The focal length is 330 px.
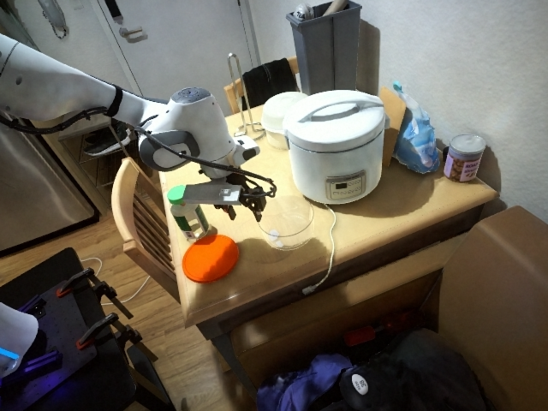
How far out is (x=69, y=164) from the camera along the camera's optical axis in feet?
6.829

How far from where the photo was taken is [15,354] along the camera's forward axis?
76.1 centimetres

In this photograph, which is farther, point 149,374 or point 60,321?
point 149,374

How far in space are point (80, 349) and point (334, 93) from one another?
0.941 m

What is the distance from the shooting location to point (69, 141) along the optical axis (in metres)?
2.226

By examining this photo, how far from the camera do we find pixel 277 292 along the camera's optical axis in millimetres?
869

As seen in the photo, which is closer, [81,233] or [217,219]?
[217,219]

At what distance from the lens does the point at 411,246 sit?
0.957 meters

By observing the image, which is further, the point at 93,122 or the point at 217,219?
the point at 93,122

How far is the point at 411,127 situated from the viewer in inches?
37.56

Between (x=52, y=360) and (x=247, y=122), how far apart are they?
1.028m

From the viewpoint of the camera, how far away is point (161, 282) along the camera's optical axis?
3.195ft

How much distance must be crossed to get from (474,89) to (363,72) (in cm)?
57.0

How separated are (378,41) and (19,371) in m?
1.444

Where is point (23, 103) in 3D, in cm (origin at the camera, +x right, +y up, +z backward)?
(-37.9, 15.5, -50.6)

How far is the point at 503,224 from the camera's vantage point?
75.2 cm

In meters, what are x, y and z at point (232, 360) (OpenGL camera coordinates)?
(-0.129, -0.481, -1.034)
